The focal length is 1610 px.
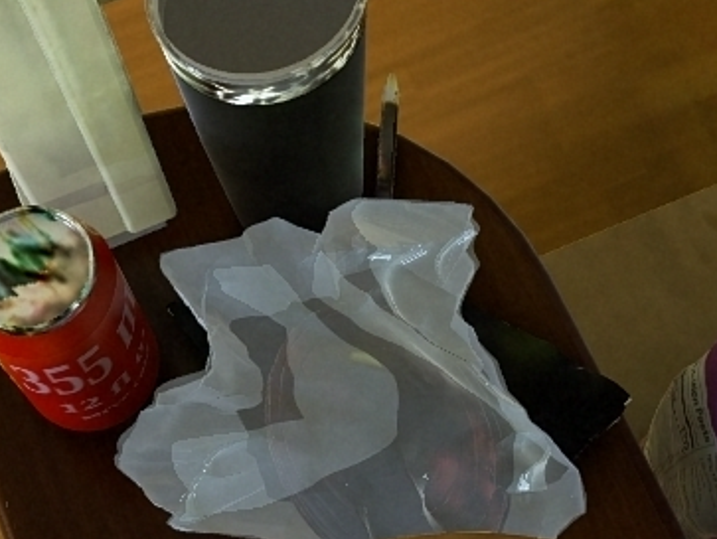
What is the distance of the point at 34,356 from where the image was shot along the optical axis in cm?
64.1

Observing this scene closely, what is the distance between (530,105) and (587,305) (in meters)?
1.060

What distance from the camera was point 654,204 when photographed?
6.249 feet

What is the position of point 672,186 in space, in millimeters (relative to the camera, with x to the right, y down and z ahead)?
(363, -96, 1912)

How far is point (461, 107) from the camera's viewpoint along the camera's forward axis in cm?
196.2

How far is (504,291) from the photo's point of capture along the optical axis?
0.767m

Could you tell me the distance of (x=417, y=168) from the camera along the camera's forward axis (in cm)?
79.3

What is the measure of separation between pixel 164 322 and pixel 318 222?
91 mm

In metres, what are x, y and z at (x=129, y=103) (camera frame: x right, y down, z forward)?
(-0.094, -0.068, 0.658)

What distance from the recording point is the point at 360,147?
28.51 inches

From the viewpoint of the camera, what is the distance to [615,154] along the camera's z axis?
75.96 inches

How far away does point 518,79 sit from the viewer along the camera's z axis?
197.1 cm

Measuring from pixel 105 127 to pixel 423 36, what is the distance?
1.364 m
